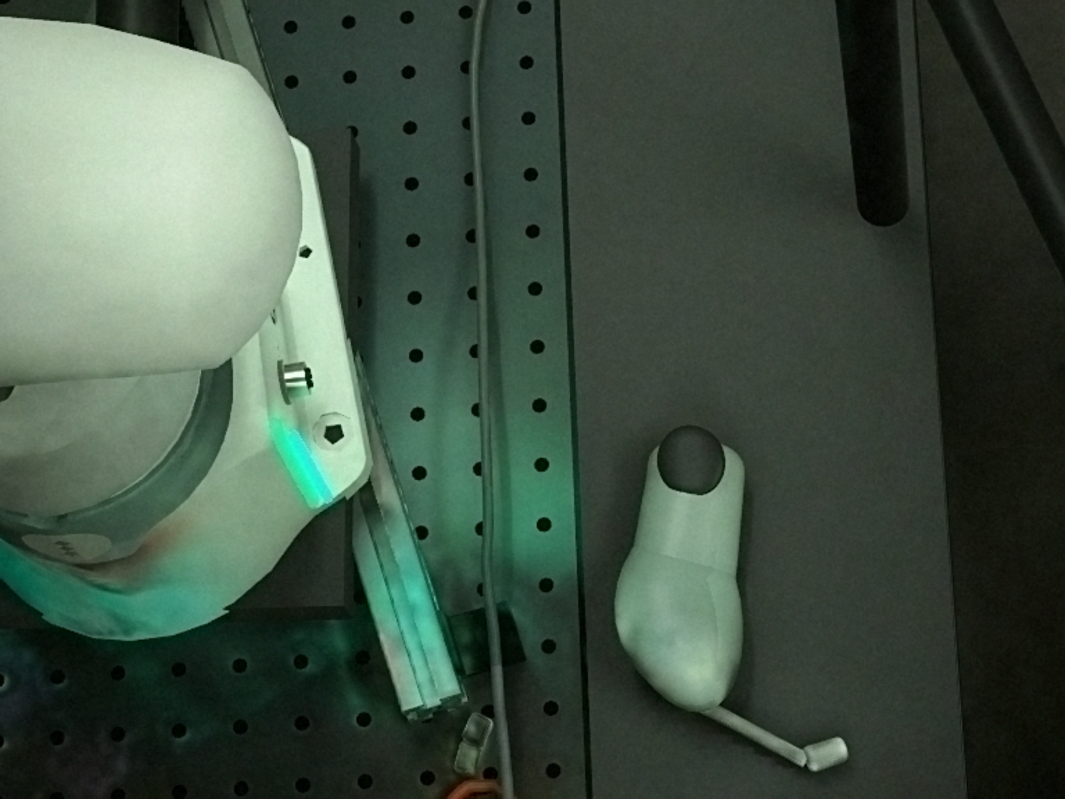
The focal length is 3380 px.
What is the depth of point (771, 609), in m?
1.370
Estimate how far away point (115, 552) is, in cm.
126.0
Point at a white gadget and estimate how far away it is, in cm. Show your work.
Pixel: (681, 569)
Edges: (678, 705), (680, 426)
Apparent span = √((680 − 678)² + (705 − 426)²) = 279 px
True span ≈ 11.4 cm
Distance = focal length × true span / apparent span = 3380 × 11.4 / 279 = 138.1 cm
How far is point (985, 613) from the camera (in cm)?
218.2
